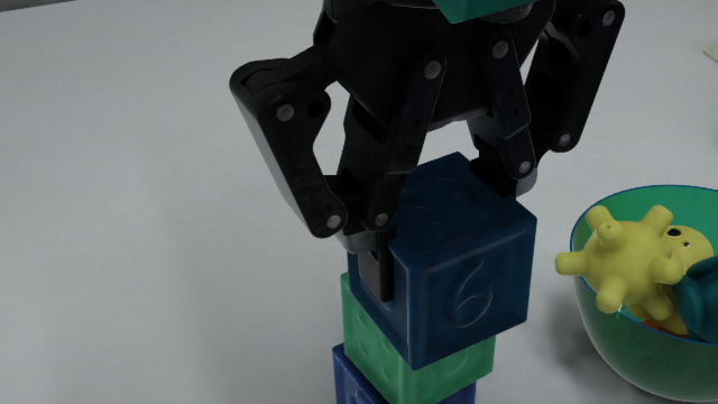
farther object (the yellow toy seen at (643, 263) | the dark blue toy block seen at (486, 256)) = the yellow toy
farther object (the surface at (100, 245) | the surface at (712, 86)) = the surface at (712, 86)
farther object (the surface at (387, 202) | the surface at (2, 223)) = the surface at (2, 223)
farther object (the surface at (407, 271) | the surface at (582, 271)) = the surface at (582, 271)
the surface at (91, 329) camera range = 60.9 cm
